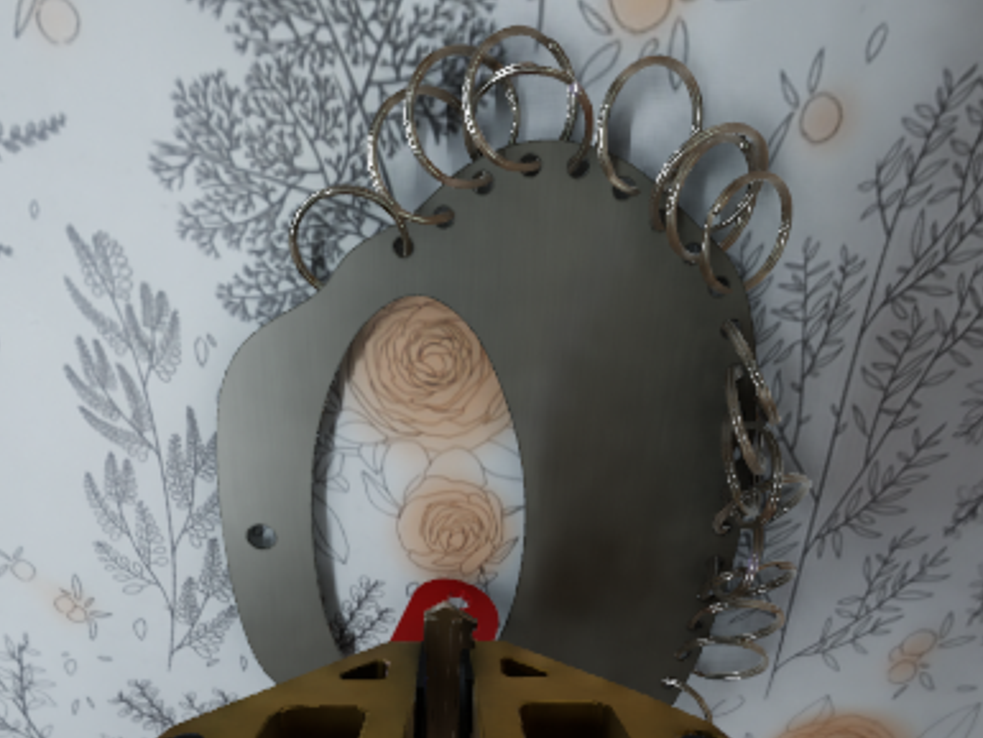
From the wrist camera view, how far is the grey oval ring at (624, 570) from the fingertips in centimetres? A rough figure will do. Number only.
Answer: 7
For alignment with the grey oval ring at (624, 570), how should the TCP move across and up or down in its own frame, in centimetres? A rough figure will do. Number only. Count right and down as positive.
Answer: [4, 2]
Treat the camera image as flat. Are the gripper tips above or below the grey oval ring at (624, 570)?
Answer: below
